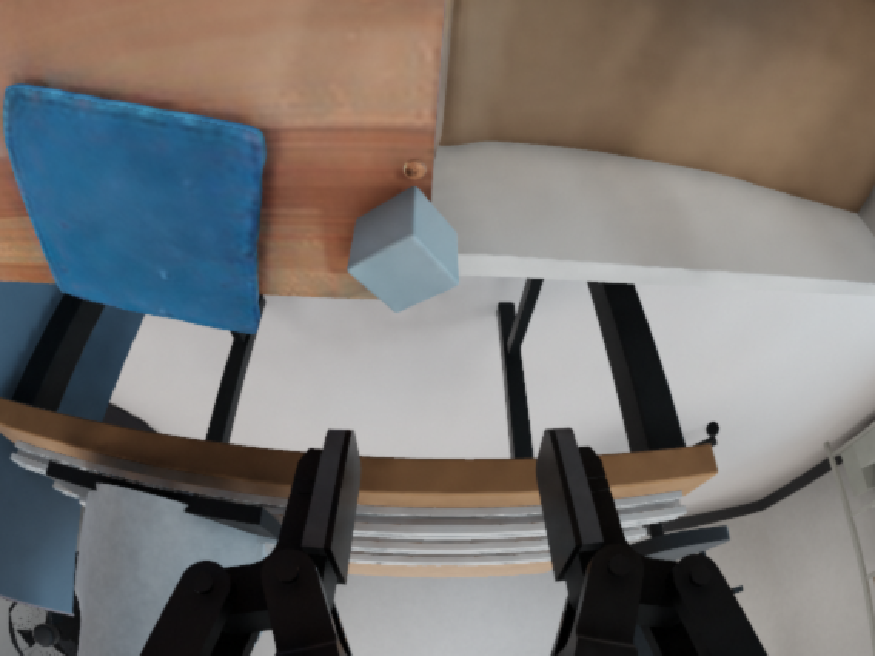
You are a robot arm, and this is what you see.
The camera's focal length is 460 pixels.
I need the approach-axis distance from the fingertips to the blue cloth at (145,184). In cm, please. 4.9 cm.
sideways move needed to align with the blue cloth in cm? Left 9.9 cm.
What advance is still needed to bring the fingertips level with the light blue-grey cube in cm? 3.4 cm.
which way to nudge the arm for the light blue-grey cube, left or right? Left.
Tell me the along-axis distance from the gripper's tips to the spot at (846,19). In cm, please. 12.7 cm.
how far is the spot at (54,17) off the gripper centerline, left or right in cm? Left 11.5 cm.
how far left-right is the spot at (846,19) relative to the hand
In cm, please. Right 22.2 cm.
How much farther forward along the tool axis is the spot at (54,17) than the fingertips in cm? 3.7 cm.
